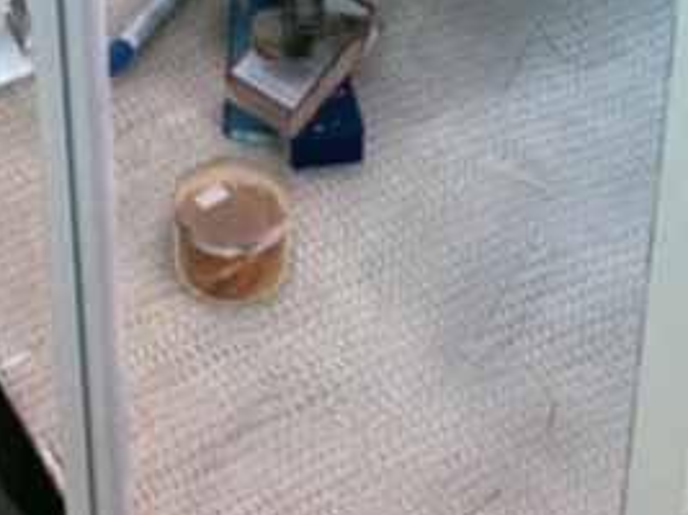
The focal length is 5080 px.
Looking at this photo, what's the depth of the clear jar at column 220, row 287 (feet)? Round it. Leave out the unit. 11
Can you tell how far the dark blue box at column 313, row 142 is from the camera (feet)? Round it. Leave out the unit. 11
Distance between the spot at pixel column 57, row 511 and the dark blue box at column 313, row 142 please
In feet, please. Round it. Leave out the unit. 1
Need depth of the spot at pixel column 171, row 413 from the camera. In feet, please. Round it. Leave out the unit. 11
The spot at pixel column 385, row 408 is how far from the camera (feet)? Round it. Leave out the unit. 11
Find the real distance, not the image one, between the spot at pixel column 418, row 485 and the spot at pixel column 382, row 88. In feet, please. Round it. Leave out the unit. 1
